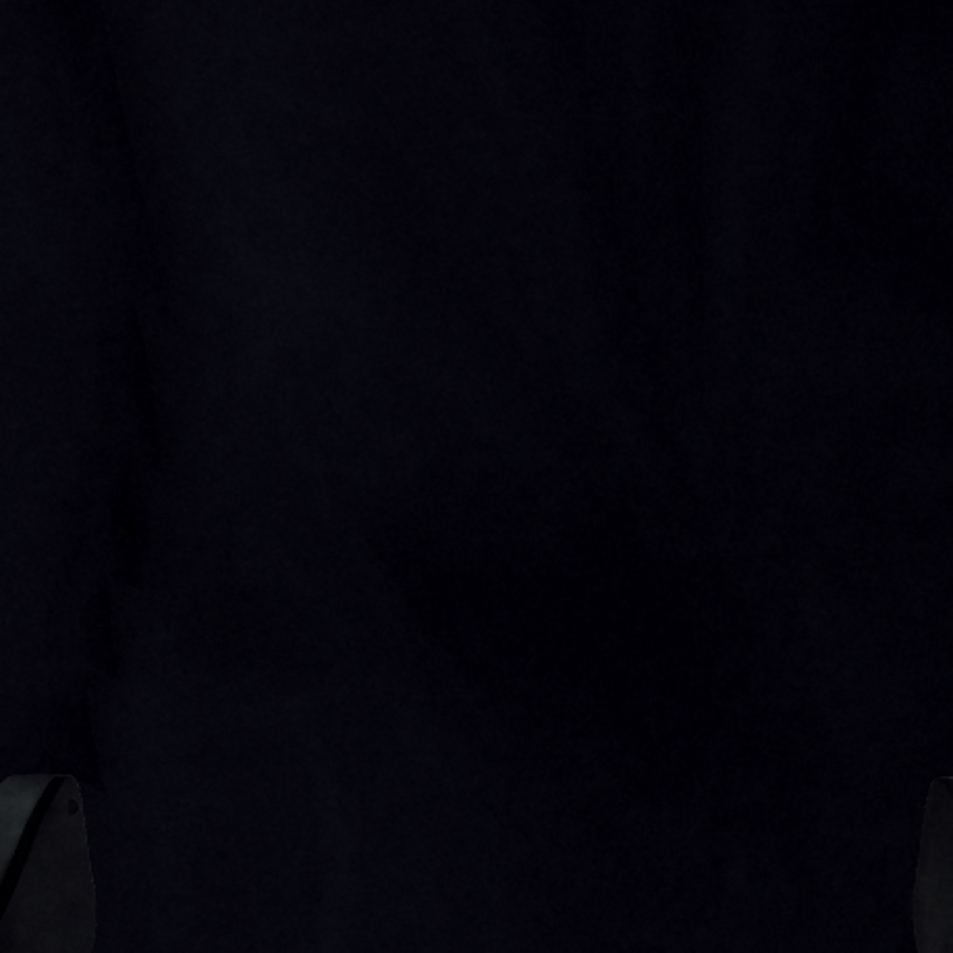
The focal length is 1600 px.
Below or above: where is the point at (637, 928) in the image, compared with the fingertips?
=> Below
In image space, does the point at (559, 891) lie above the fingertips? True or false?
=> False
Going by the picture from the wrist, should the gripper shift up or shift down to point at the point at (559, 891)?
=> down
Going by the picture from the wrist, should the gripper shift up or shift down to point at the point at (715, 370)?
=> up
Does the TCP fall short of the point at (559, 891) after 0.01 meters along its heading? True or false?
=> True
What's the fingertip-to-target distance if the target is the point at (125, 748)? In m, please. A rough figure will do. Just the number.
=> 0.06
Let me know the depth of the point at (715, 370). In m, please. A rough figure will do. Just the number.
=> 0.16
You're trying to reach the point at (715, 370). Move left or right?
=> right
